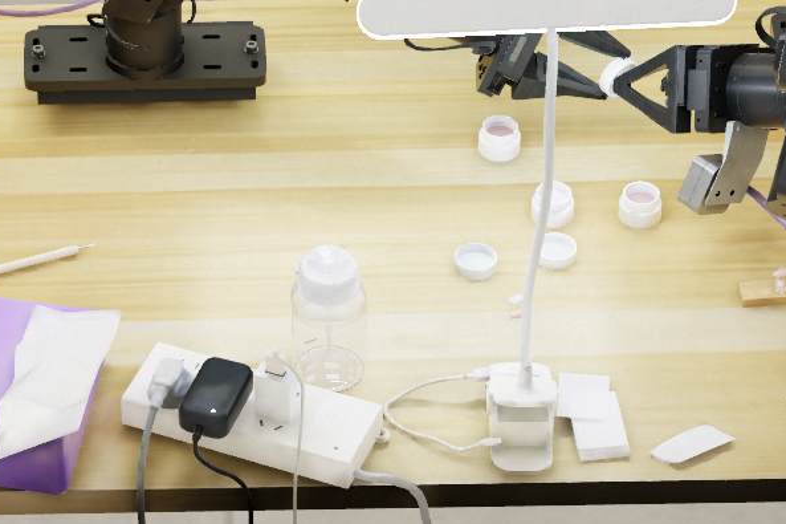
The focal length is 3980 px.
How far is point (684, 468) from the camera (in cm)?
299.4
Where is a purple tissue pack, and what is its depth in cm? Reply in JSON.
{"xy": [32, 358], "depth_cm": 299.0}
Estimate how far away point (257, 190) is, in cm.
323.0
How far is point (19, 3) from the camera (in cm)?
462.9
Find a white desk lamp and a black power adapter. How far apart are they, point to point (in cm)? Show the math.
White desk lamp: at (512, 413), depth ≈ 299.5 cm
Black power adapter: at (231, 392), depth ≈ 297.1 cm
Difference across the image ≈ 21.2 cm
Depth difference = 299.5 − 297.1 = 2.4 cm
Total distance = √(difference across the image² + depth difference²) = √(21.2² + 2.4²) = 21.3 cm
